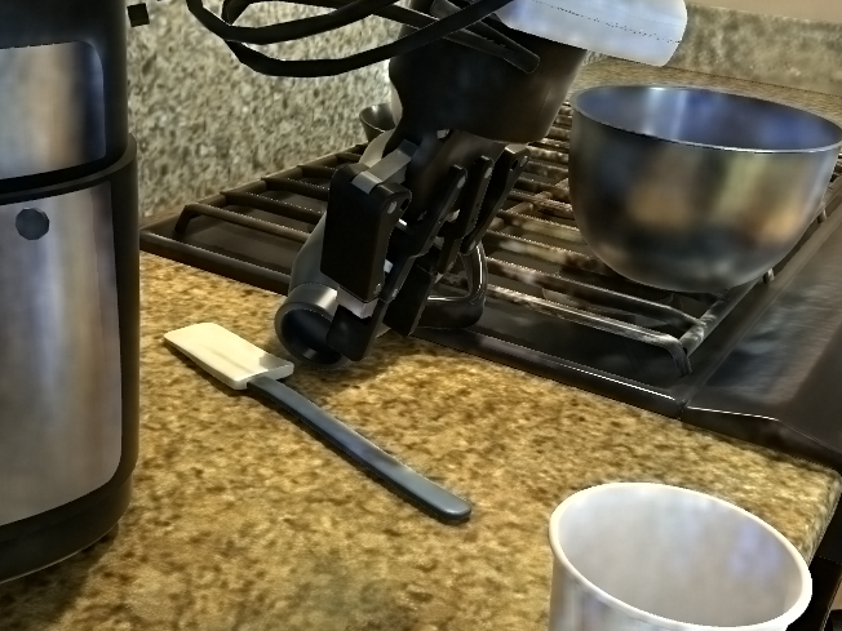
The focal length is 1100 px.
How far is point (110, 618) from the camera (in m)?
0.502
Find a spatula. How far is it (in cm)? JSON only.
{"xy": [205, 350], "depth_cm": 73.7}
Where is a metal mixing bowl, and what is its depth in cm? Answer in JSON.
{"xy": [736, 156], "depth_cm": 72.2}
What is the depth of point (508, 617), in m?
0.522
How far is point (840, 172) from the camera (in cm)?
119.7
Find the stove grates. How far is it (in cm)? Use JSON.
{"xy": [716, 301], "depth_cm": 82.6}
